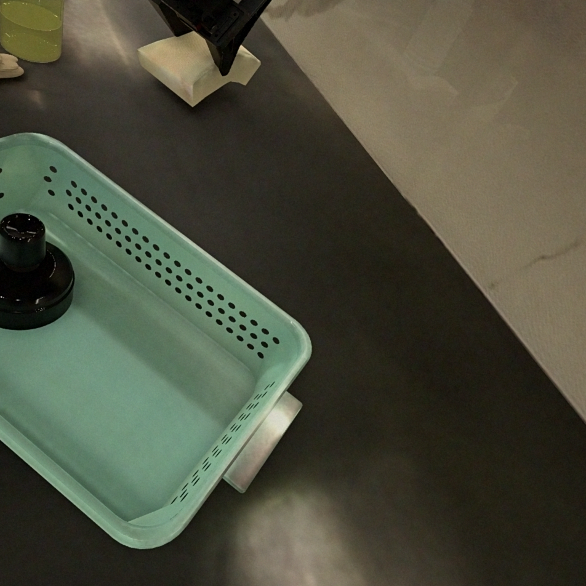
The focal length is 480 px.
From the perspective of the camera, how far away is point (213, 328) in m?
0.370

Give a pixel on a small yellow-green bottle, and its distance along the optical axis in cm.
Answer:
[29, 24], 48.5 cm

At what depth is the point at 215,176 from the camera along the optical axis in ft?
1.697

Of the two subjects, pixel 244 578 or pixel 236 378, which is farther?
pixel 236 378

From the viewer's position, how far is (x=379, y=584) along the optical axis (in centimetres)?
30.9

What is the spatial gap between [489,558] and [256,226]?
1.143ft

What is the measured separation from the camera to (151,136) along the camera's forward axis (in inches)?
20.41

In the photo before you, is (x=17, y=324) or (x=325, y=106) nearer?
(x=17, y=324)

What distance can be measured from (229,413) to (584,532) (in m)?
0.317

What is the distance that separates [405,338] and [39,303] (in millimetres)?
321

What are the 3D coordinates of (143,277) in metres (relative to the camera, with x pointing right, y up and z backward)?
(-0.120, 0.013, -0.379)

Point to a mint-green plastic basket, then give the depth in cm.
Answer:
(100, 397), 31.1 cm

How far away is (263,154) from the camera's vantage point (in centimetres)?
58.3

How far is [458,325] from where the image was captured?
1.691 ft

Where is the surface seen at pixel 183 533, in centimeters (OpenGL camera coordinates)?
(-6.5, -14.2, -28.3)

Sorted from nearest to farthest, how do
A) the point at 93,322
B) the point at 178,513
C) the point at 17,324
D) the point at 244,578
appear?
the point at 178,513 < the point at 244,578 < the point at 17,324 < the point at 93,322

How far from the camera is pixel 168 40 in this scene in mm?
557

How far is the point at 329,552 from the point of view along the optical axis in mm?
309

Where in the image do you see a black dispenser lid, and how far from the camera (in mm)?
(14, 273), 306 mm

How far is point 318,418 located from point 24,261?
23.4 centimetres
